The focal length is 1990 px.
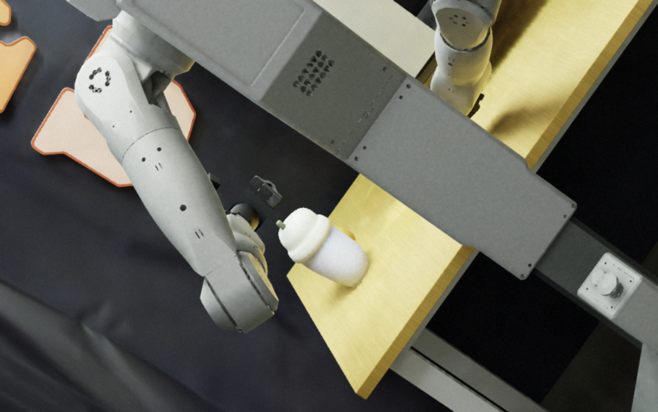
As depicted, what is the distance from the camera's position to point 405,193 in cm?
339.8

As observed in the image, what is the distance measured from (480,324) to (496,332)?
4.4cm

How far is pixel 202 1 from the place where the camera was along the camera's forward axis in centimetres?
310.0

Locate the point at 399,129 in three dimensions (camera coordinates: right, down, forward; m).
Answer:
(0.119, -0.130, 3.373)

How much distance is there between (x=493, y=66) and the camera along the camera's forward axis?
13.619 feet

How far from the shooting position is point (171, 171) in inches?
125.80

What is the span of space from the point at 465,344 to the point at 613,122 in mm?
623

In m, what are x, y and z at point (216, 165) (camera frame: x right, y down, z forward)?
(-0.254, -0.091, 4.486)

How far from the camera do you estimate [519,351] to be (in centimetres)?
471.3

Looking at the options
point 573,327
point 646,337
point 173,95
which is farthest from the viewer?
point 573,327

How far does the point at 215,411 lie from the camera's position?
14.955ft

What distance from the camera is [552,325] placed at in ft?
15.47

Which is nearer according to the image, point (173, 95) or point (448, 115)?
point (448, 115)

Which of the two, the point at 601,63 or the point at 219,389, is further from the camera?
the point at 219,389

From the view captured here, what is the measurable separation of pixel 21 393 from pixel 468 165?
1.04m

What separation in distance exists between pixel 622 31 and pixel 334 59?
71.1 cm

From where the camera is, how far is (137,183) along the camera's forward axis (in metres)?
3.23
